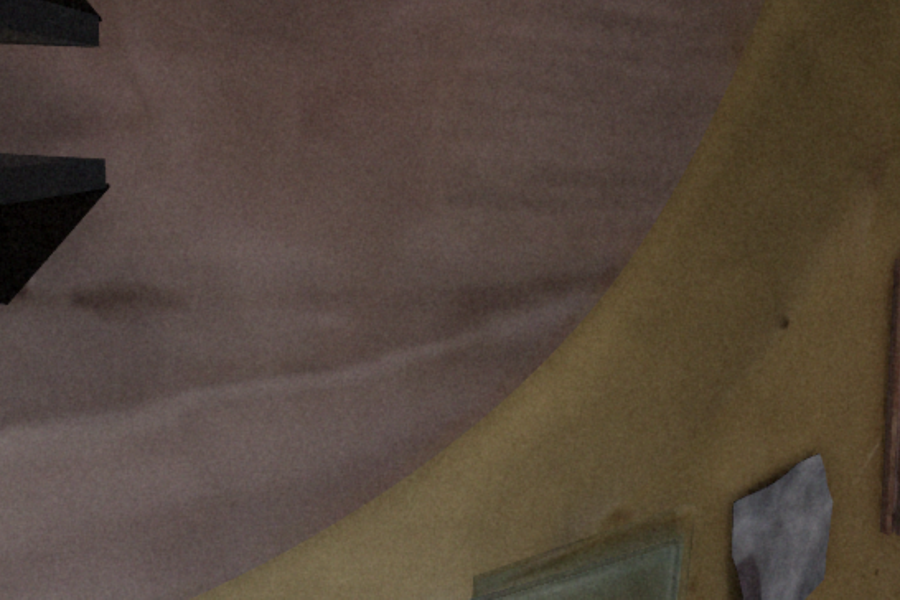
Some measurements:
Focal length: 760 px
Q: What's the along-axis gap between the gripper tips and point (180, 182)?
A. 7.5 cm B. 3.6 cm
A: A
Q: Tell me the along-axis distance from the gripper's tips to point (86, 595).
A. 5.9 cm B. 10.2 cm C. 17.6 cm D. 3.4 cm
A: A
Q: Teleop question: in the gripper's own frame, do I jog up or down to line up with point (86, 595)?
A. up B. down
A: B
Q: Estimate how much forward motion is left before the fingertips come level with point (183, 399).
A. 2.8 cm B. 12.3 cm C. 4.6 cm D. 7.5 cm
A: D
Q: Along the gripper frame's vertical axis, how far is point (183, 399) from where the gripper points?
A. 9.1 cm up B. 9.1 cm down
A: B
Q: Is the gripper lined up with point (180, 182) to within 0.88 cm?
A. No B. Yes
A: A
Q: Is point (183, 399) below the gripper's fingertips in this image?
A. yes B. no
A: A
